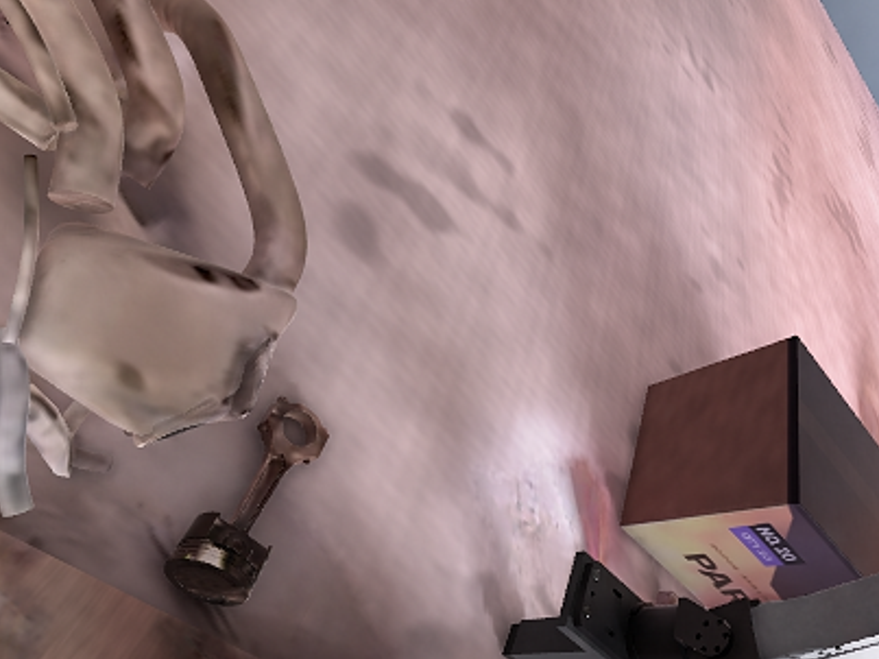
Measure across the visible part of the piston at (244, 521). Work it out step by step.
Actual size ≈ 19.7 cm
Endpoints: (196, 597), (314, 412)
Apparent size = √((314 − 196)² + (597 − 412)²) = 219 px
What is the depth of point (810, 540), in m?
0.878
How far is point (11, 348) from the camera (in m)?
0.401
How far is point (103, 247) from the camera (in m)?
0.440
